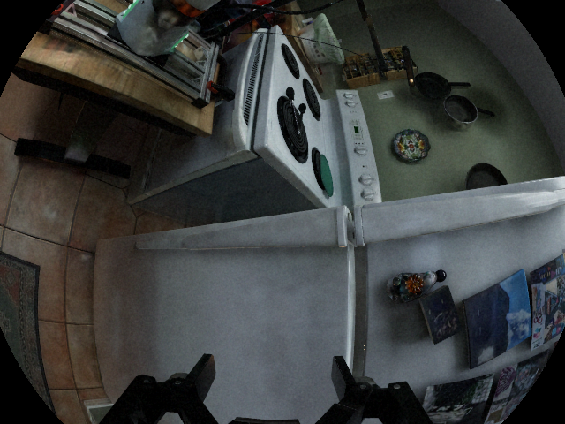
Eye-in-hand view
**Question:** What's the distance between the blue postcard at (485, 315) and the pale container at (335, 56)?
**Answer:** 1393 mm

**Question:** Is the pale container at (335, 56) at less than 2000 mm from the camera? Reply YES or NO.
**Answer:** YES

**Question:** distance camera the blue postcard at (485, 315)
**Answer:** 120 mm

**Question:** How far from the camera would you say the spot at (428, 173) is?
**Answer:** 879 mm

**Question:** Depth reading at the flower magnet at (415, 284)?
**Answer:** 161 mm

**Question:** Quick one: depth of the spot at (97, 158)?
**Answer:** 641 mm

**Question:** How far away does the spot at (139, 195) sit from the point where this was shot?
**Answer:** 782 mm

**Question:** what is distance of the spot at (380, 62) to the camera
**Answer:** 625 mm

